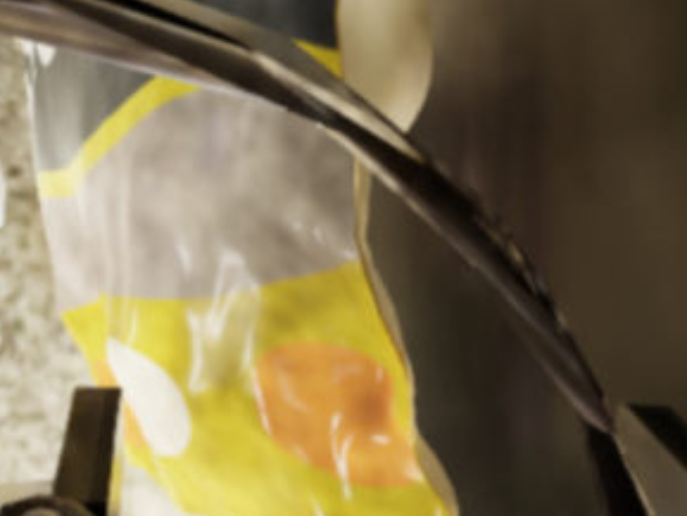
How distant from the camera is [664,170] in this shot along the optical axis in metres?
0.21

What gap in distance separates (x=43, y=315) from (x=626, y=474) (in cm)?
56.1

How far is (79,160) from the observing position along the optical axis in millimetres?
184

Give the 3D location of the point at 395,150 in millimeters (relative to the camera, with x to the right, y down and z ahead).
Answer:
(3, -7, 64)

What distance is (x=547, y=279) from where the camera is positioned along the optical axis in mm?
250

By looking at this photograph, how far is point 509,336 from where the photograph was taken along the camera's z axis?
0.871 feet

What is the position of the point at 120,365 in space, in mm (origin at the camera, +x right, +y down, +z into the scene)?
(-37, 18, 163)

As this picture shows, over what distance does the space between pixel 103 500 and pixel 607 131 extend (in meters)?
0.15

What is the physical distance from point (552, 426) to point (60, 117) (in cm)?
13.2

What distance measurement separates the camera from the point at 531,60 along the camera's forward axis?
0.27 meters

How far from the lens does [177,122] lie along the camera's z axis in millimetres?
155

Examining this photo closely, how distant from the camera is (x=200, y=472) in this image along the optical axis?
16.1 cm

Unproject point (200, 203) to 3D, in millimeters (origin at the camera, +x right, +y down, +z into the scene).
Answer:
(-21, -8, 150)

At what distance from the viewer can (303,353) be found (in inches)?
5.63

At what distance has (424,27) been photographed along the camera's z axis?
0.605ft

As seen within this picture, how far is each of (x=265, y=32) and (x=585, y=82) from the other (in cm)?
19.2
